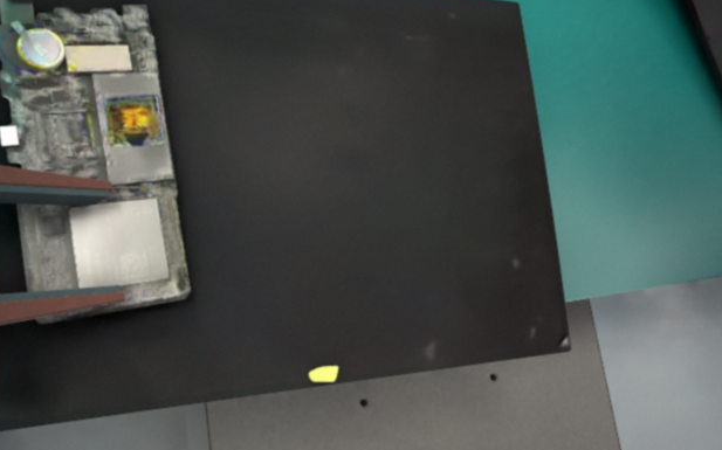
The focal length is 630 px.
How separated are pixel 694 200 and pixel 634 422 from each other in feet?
3.244

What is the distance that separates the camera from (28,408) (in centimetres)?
29.0

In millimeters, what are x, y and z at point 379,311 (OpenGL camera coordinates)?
(11, -50, -368)

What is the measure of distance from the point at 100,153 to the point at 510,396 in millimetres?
672

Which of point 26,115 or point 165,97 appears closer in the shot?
point 26,115

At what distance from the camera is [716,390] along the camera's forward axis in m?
1.490

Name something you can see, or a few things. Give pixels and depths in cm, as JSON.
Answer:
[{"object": "yellow block", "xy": [330, 373], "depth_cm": 34.8}]

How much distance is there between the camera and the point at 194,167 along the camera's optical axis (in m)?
0.341

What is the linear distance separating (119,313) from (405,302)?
0.158 m

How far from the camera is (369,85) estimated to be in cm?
39.3

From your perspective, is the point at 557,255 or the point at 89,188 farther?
the point at 557,255

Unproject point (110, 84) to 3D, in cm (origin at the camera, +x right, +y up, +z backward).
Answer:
(-12.5, 7.0, -31.7)

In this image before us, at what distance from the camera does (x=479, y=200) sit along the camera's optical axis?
409 mm

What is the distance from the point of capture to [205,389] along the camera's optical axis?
12.70 inches

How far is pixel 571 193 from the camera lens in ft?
1.661

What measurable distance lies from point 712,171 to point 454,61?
30.5 cm

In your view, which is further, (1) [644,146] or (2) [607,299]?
(2) [607,299]

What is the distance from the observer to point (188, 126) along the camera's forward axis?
1.129 feet
